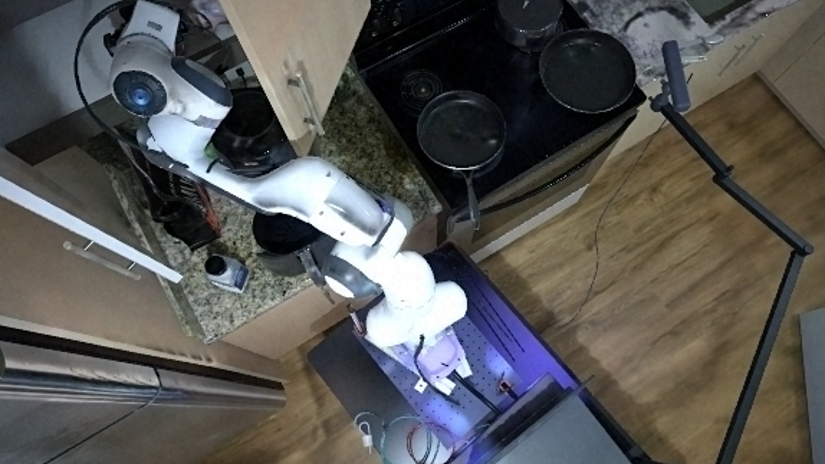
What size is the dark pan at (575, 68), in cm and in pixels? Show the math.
Real span ≈ 31.2 cm
Edge pixels: (543, 49), (630, 92)
Span in pixels = sqrt((630 - 543)^2 + (92 - 49)^2) = 97 px
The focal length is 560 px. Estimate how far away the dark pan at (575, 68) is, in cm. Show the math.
Distance = focal length * real span / span in pixels = 560 * 31.2 / 97 = 180.1 cm
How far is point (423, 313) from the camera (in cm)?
121.0
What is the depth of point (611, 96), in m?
1.816
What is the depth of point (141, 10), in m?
0.888
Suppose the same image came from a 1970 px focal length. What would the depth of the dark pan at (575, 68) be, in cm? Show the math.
Distance = focal length * real span / span in pixels = 1970 * 31.2 / 97 = 633.6 cm
